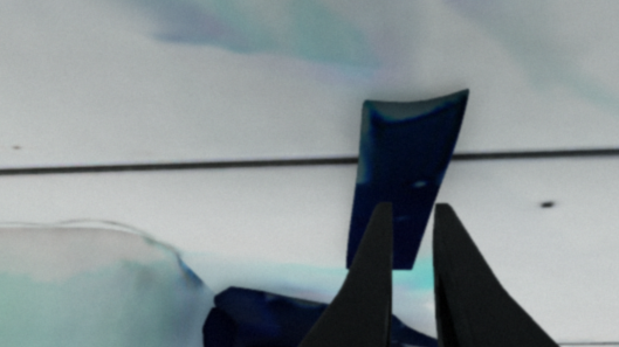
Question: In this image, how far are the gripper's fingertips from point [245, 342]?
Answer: 17.8cm

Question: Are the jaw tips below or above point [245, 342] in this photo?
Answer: above

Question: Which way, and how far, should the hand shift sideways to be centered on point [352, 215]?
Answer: left 1.6cm

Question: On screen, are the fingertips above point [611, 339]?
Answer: yes

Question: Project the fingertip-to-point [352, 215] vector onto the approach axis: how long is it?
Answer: 2.2cm

